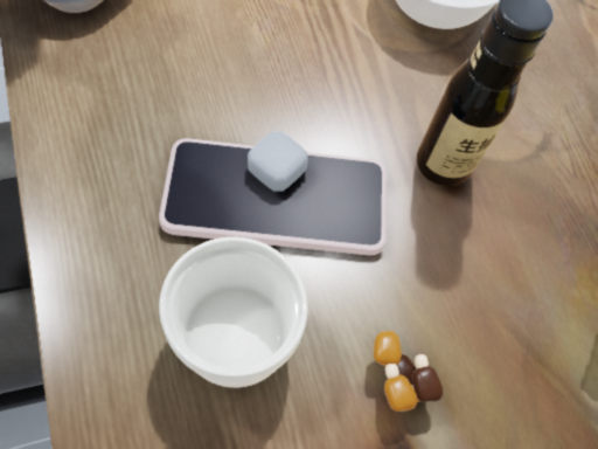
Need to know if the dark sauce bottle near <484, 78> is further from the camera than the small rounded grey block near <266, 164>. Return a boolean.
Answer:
false
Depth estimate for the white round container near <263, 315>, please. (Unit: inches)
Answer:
16.6
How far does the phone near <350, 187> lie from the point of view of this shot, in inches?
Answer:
18.2
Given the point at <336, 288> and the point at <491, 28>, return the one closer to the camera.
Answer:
point at <491, 28>
